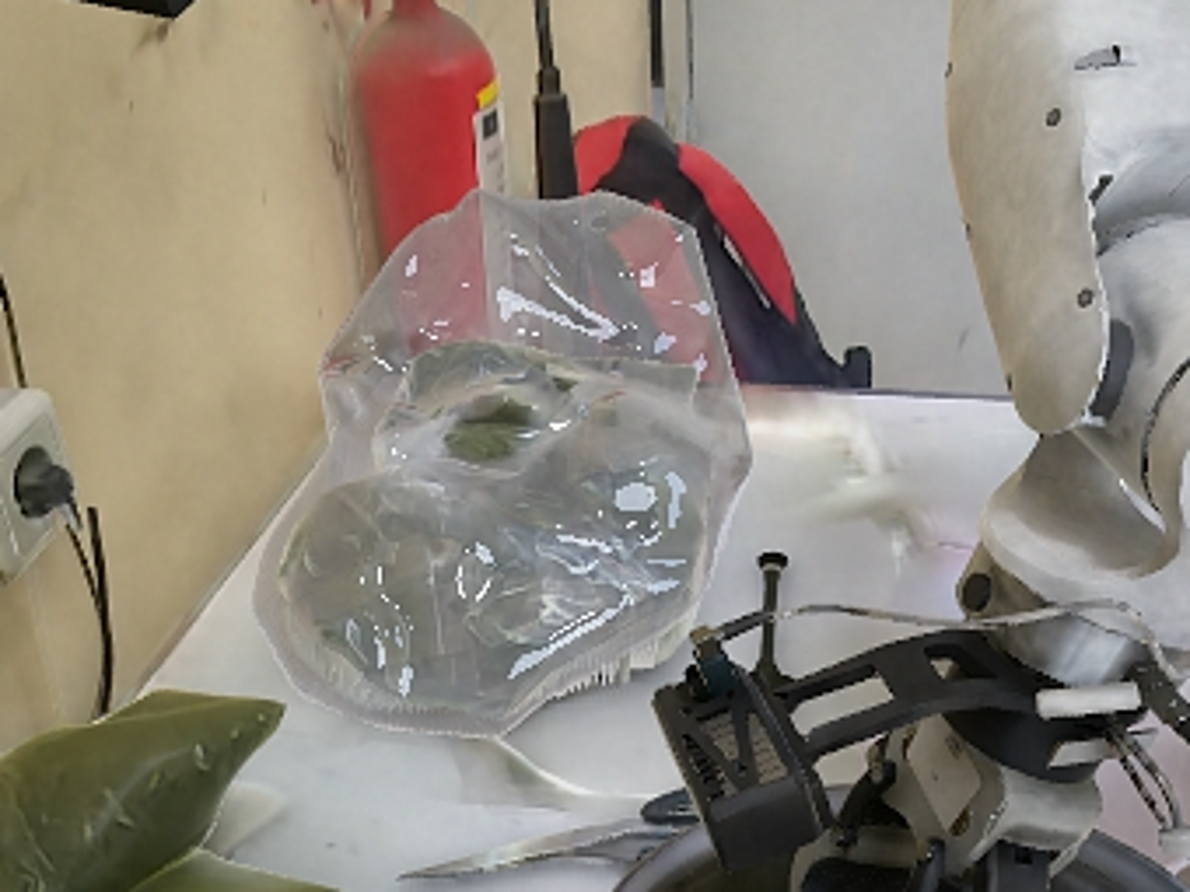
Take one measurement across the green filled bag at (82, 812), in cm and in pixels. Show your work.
True size ≈ 9.1 cm
Endpoints: (35, 737), (131, 888)
Size in pixels = √((131 − 35)² + (888 − 737)²) = 179 px
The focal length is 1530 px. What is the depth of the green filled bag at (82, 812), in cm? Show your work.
Depth = focal length × true size ÷ size in pixels = 1530 × 9.1 ÷ 179 = 77.8 cm
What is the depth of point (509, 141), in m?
1.646
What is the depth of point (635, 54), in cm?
215.1
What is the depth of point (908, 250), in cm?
225.9
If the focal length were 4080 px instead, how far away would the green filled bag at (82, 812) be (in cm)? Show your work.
Depth = focal length × true size ÷ size in pixels = 4080 × 9.1 ÷ 179 = 207.4 cm
